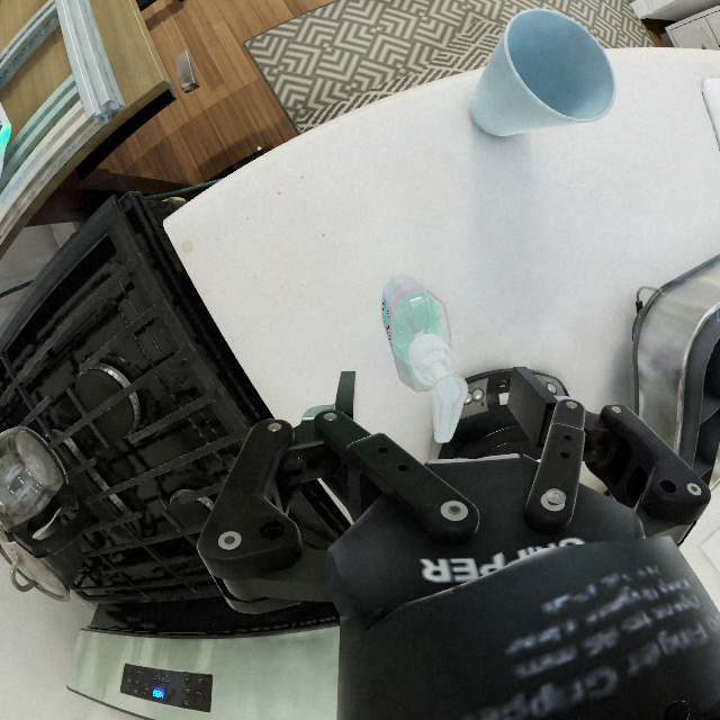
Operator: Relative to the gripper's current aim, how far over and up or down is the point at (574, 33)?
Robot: right by 11.3 cm and up by 23.3 cm
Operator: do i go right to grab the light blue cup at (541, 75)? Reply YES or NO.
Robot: YES
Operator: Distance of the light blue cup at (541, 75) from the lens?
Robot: roughly 20.1 cm
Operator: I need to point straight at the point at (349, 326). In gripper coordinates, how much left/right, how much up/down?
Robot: left by 5.0 cm and down by 2.7 cm
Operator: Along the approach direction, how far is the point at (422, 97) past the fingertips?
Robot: roughly 17.9 cm
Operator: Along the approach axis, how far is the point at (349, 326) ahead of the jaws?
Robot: roughly 17.2 cm
